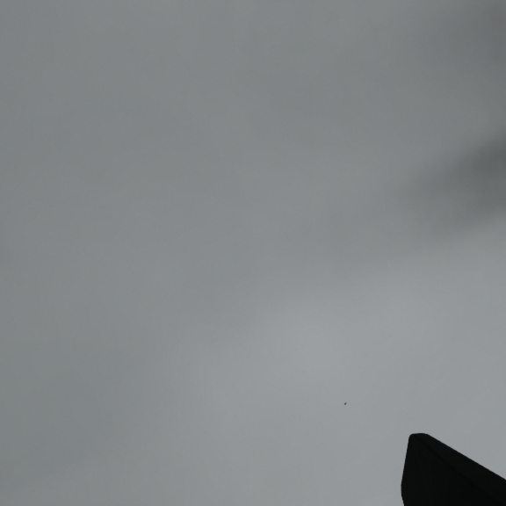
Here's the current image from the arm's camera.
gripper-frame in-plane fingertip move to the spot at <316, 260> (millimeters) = 68 to the right / 44 down
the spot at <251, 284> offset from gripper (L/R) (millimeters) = 35 to the right
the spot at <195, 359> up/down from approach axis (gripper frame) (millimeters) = 88 down
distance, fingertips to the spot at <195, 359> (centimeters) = 19.0
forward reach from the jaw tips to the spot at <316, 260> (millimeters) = 189
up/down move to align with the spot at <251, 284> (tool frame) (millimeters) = 51 down
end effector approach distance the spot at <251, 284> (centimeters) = 17.7
